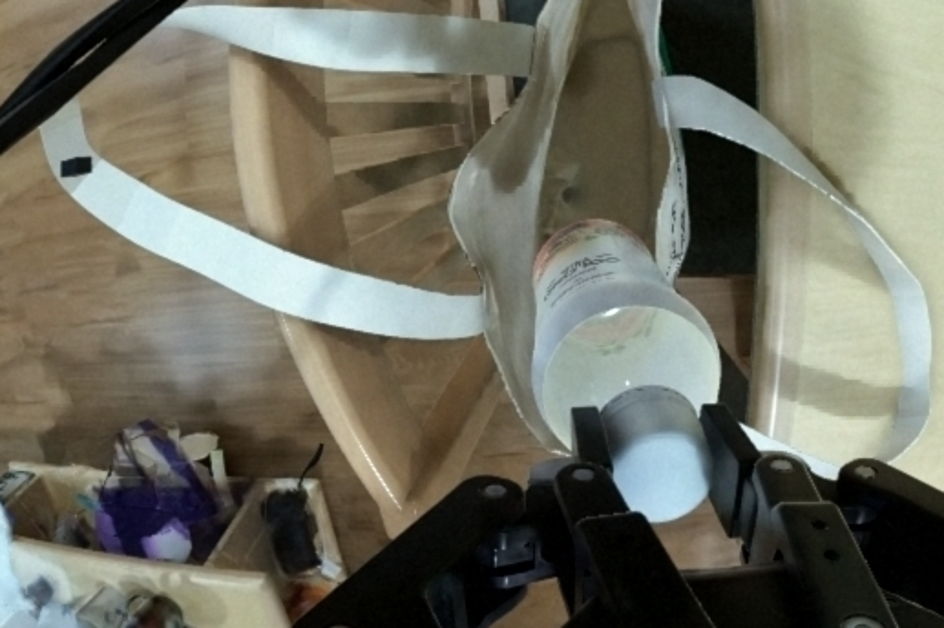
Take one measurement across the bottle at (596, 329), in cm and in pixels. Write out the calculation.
Real size ≈ 5.4 cm
Opposite edges: (535, 346), (691, 305)
Size in pixels = √((691 − 535)² + (346 − 305)²) = 161 px
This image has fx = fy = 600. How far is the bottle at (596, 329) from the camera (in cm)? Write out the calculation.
Distance = focal length × real size ÷ size in pixels = 600 × 5.4 ÷ 161 = 20.1 cm
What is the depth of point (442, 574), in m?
0.09
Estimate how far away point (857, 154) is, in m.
0.37
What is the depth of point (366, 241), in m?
0.37
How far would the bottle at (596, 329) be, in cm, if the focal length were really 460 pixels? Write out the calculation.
Distance = focal length × real size ÷ size in pixels = 460 × 5.4 ÷ 161 = 15.4 cm
